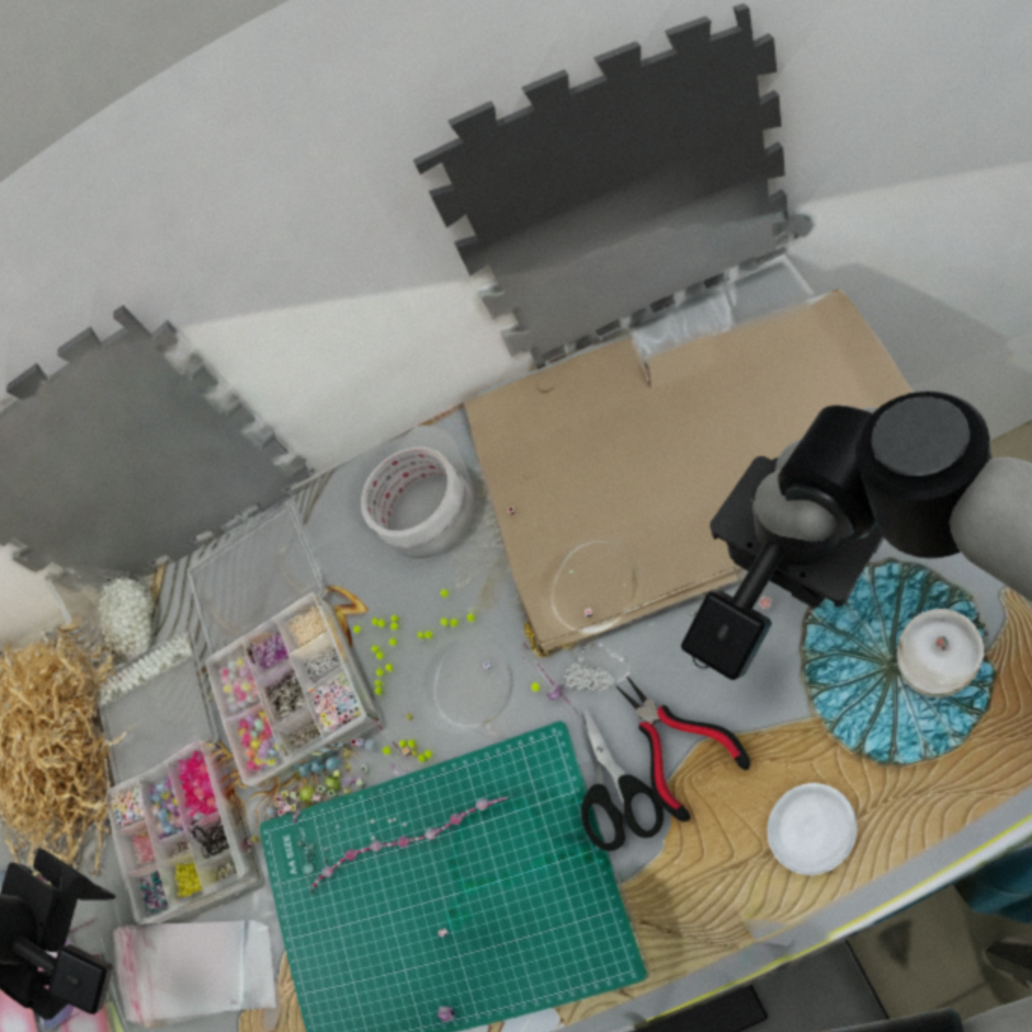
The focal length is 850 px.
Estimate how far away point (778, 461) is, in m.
0.49
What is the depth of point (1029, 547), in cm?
32.5
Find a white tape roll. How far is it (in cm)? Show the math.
Position in the image: (431, 523)
Edge pixels: (376, 531), (447, 461)
Size in pixels = sqrt((447 - 376)^2 + (531 - 461)^2) = 100 px
Actual size: about 9.0 cm
Distance = focal length * actual size / size in pixels = 850 * 9.0 / 100 = 76.5 cm
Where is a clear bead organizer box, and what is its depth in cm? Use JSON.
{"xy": [148, 723], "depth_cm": 75.6}
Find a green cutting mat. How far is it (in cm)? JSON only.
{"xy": [529, 896], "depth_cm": 61.8}
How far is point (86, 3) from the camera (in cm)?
40.0
